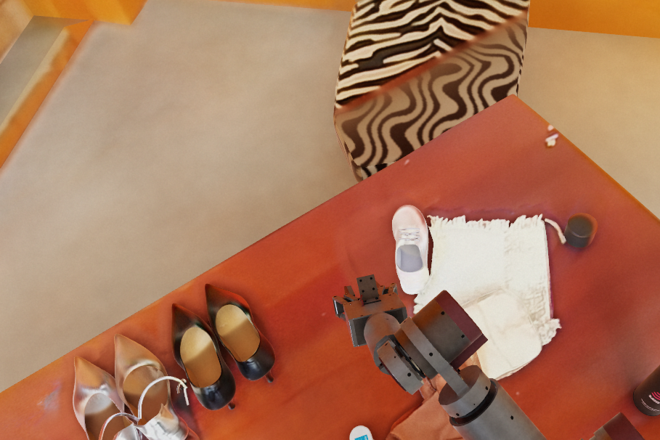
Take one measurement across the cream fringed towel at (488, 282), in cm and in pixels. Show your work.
Actual span ≈ 22.2 cm
Edge pixels: (427, 283), (551, 281)
Apparent span = sqrt((551 - 427)^2 + (283 - 281)^2) = 124 px
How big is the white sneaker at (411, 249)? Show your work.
Actual span ≈ 17.8 cm
Edge pixels: (407, 204), (416, 293)
Apparent span = sqrt((416 - 407)^2 + (293 - 204)^2) = 89 px
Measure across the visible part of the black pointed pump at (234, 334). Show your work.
Actual span ≈ 6.6 cm
Edge pixels: (221, 343), (255, 323)
Apparent span = sqrt((255 - 221)^2 + (343 - 323)^2) = 39 px
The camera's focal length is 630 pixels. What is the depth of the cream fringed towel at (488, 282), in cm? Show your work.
Depth = focal length * actual span / apparent span = 630 * 22.2 / 124 = 112.8 cm
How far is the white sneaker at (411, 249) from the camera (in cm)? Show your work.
Depth = focal length * actual span / apparent span = 630 * 17.8 / 89 = 126.0 cm
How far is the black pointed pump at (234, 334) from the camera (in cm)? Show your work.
Depth = focal length * actual span / apparent span = 630 * 6.6 / 39 = 106.6 cm
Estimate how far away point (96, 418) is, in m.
1.07
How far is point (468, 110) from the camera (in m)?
1.75
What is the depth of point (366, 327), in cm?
83.0
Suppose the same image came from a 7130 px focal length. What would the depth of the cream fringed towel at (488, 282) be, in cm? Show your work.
Depth = focal length * actual span / apparent span = 7130 * 22.2 / 124 = 1276.5 cm
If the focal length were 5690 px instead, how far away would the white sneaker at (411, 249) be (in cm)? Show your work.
Depth = focal length * actual span / apparent span = 5690 * 17.8 / 89 = 1138.0 cm
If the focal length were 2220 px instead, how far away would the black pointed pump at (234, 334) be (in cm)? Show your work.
Depth = focal length * actual span / apparent span = 2220 * 6.6 / 39 = 375.7 cm
